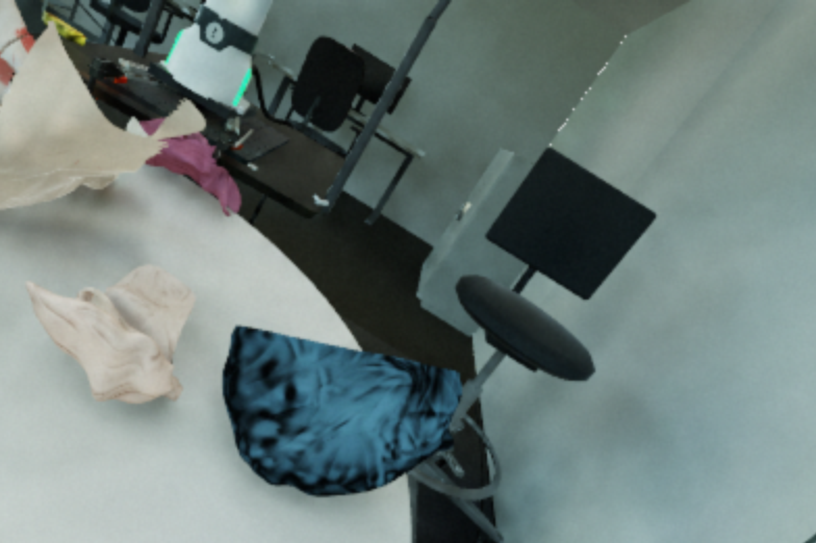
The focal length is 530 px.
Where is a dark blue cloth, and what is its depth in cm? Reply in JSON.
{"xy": [298, 425], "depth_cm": 37.6}
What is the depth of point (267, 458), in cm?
35.7
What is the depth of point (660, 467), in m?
1.28
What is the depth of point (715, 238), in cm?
161.5
